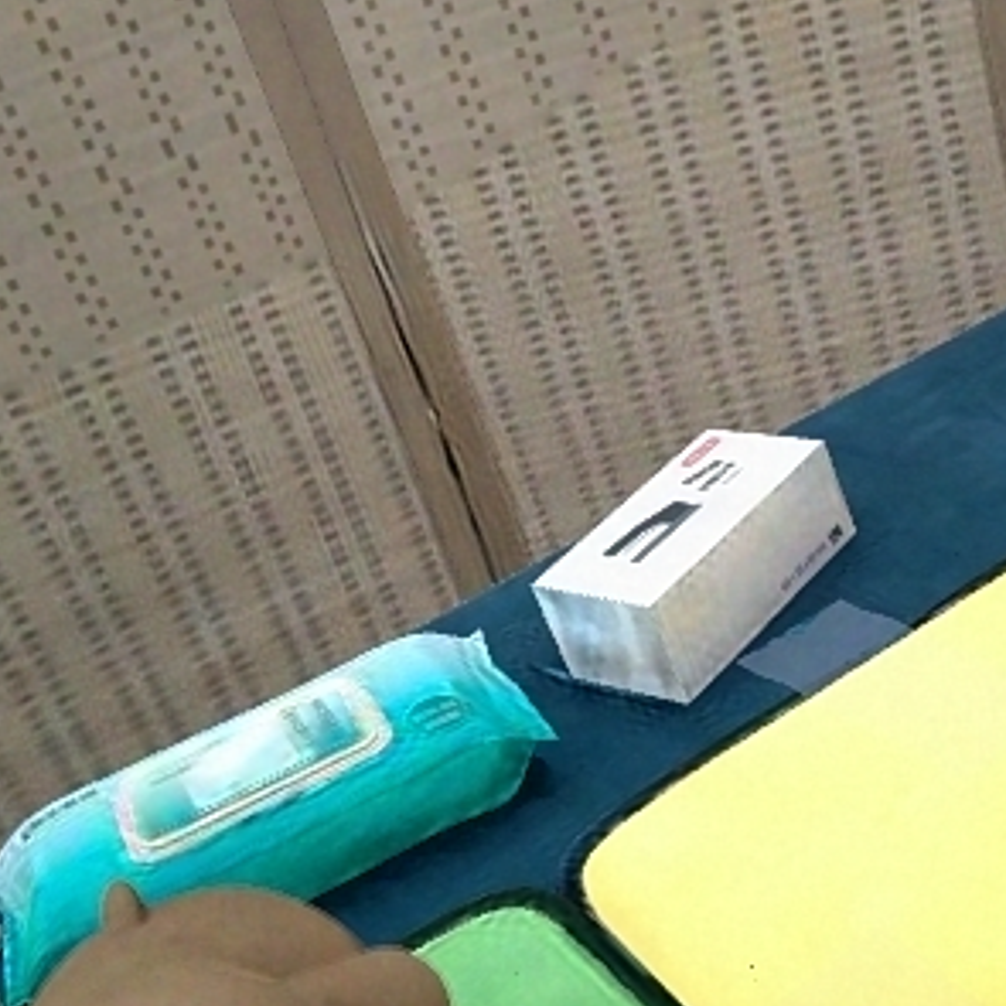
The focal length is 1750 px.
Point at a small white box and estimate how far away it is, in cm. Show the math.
Position in the image: (670, 547)
Endpoints: (573, 676), (827, 450)
Size in the image = √((827 − 573)² + (676 − 450)²) = 340 px
Physical size ≈ 14.5 cm
Distance = focal length × physical size / size in the image = 1750 × 14.5 / 340 = 74.6 cm
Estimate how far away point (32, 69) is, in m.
1.092
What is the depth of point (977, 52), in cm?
123.9
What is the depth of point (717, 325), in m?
1.309
